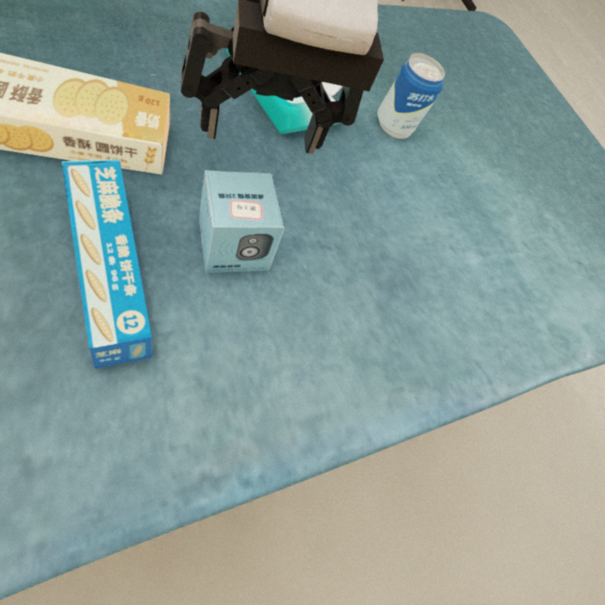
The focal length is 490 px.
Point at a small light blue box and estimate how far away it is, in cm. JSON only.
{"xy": [250, 202], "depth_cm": 49.0}
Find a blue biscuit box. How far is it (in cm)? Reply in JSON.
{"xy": [124, 331], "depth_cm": 42.5}
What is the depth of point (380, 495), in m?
1.230
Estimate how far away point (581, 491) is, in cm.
142.0
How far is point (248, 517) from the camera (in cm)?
110.9
